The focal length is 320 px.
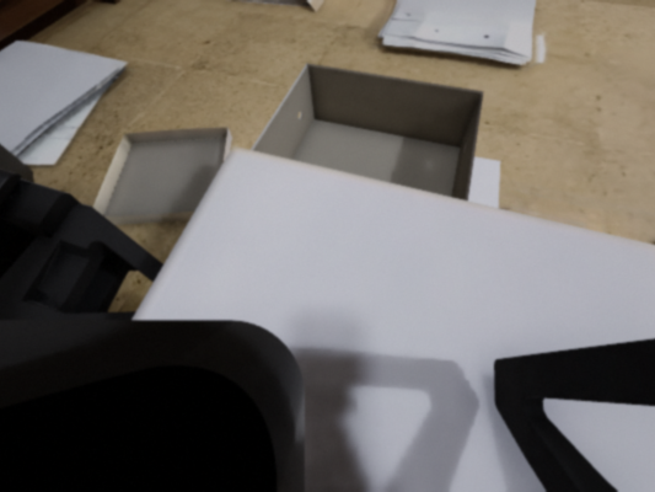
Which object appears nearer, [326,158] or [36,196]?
[36,196]

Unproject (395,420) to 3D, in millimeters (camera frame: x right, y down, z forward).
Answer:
(21, 54, 98)

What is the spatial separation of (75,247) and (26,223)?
2.0 centimetres

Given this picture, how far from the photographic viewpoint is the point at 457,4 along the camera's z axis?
0.83 m

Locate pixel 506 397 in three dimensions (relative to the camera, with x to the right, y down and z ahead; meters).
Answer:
(0.052, 0.043, 0.089)

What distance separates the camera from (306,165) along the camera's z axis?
15.0 cm

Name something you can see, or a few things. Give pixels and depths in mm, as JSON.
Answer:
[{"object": "white flat sheet", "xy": [28, 140], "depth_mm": 631}]

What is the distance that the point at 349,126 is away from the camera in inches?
16.18

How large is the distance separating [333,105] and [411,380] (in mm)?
363

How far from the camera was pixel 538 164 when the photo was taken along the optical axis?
559 mm

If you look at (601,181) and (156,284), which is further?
(601,181)

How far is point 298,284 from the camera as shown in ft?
0.39

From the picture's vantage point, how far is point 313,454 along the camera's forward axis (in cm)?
9.3

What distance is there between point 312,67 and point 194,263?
1.048 feet

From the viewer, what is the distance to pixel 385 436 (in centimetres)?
9.6

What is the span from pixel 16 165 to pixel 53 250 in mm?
532

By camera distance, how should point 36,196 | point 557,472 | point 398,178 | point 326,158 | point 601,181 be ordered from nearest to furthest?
1. point 557,472
2. point 36,196
3. point 398,178
4. point 326,158
5. point 601,181

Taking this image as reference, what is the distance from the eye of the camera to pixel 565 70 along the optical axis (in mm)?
693
